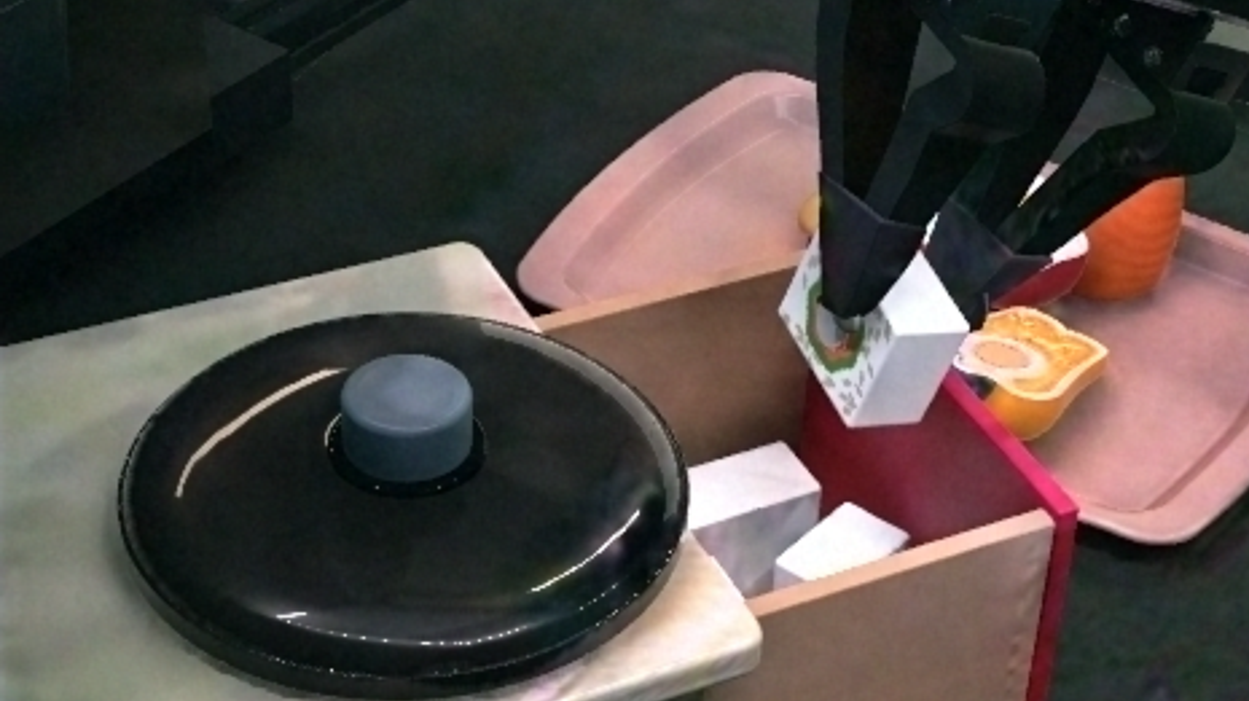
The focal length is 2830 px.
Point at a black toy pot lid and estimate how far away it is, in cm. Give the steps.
Location: (361, 490)
Edges: (118, 506), (690, 506)
Span in pixels = 690 - 118 = 572 px
Actual span ≈ 11.2 cm
Depth = focal length · actual span / span in pixels = 2830 · 11.2 / 572 = 55.4 cm
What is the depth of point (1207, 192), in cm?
89.7
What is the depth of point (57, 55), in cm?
79.2
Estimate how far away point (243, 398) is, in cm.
57.9
